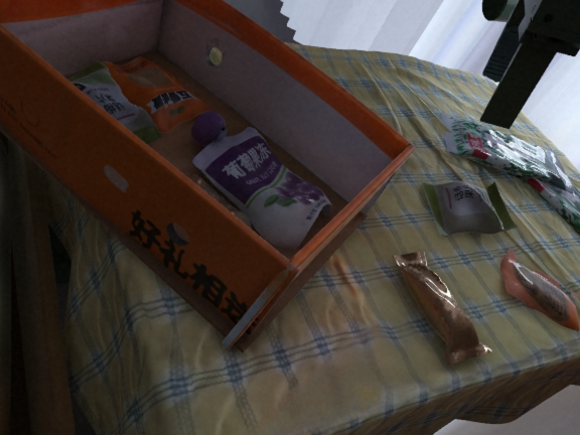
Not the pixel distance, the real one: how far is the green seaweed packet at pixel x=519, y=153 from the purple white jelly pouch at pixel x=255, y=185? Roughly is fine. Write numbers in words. thirty-six centimetres
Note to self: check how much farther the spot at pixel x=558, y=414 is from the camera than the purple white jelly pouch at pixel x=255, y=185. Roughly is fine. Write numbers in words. forty centimetres
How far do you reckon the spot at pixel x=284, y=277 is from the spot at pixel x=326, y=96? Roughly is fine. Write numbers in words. twenty centimetres
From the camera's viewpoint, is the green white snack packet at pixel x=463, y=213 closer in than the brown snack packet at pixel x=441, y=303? no
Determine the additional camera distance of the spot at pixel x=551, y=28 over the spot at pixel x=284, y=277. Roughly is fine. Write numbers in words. eight centimetres
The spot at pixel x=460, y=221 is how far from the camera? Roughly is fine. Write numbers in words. forty-five centimetres
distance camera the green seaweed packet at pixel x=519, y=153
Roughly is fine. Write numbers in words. fifty-seven centimetres
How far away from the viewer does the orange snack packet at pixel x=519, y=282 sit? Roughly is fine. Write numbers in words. forty-two centimetres
